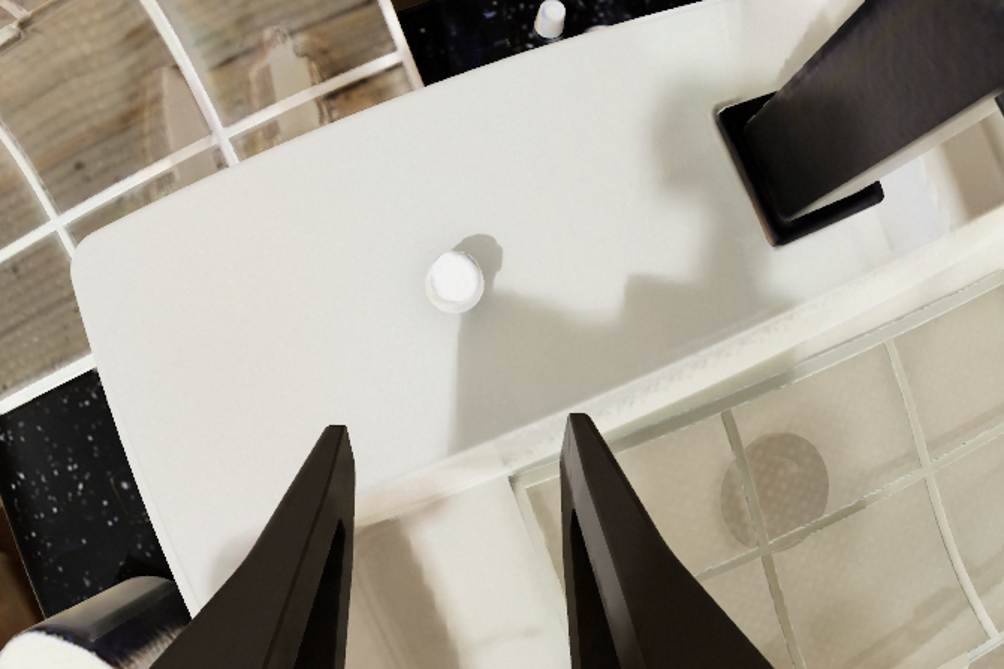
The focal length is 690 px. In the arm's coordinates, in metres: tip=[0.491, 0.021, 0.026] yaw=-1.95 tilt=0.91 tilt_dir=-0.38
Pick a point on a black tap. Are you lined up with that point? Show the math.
Black tap: at (941, 29)
Spot straight below the gripper: (458, 426)
Error right in the picture ≈ 0.085 m
Error up in the picture ≈ 0.067 m
Picture right, in the arm's axes = (cos(yaw), sin(yaw)) = (cos(-1.95), sin(-1.95)) = (-0.370, -0.929)
Picture up, in the arm's axes = (-sin(yaw), cos(yaw)) = (0.929, -0.370)
Move = error right × picture right + error up × picture up = 0.085 × (-0.370, -0.929) + 0.067 × (0.929, -0.370) = (0.031, -0.104) m
New position = tip + move = (0.491, 0.021) + (0.031, -0.104) = (0.522, -0.083) m
Length of the move = √(0.031² + (-0.104)²) = 0.109 m
Lined up (within 0.02 m)? 0.109 ≥ 0.02, so no
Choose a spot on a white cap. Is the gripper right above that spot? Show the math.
White cap: at (460, 289)
Spot straight below the gripper: (458, 426)
Error right in the picture ≈ 0.000 m
Error up in the picture ≈ 0.032 m
Picture right, in the arm's axes = (cos(yaw), sin(yaw)) = (cos(-1.95), sin(-1.95)) = (-0.370, -0.929)
Picture up, in the arm's axes = (-sin(yaw), cos(yaw)) = (0.929, -0.370)
Move = error right × picture right + error up × picture up = 0.000 × (-0.370, -0.929) + 0.032 × (0.929, -0.370) = (0.030, -0.012) m
New position = tip + move = (0.491, 0.021) + (0.030, -0.012) = (0.521, 0.009) m
Length of the move = √(0.030² + (-0.012)²) = 0.032 m
Lined up (within 0.02 m)? 0.032 ≥ 0.02, so no
